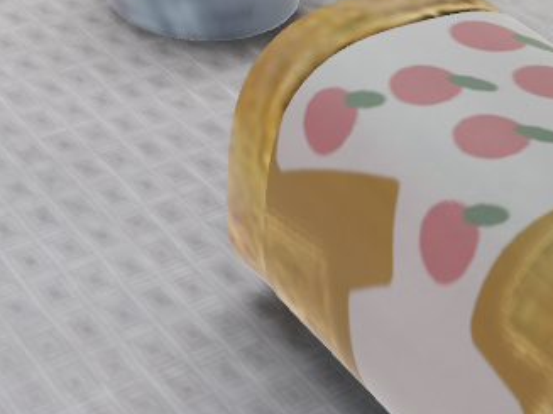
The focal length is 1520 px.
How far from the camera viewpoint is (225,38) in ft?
1.195

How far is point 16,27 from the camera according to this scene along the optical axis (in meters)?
0.366

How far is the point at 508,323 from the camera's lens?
0.207 m

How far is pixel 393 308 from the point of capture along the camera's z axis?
229 millimetres

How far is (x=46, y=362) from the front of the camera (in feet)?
0.869

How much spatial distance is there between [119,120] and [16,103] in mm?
24

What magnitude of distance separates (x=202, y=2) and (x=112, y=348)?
0.379ft

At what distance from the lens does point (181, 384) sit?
262mm

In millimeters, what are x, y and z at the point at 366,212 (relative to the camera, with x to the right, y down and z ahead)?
(14, 1, 231)

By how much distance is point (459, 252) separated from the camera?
0.707ft

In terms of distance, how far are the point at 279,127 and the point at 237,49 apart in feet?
0.389

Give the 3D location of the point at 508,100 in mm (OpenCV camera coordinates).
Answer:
(35, -16, 233)

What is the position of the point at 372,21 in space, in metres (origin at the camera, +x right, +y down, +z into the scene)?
(0.016, -0.031, 0.253)

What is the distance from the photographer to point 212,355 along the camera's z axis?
26.9cm

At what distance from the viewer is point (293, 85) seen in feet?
0.812
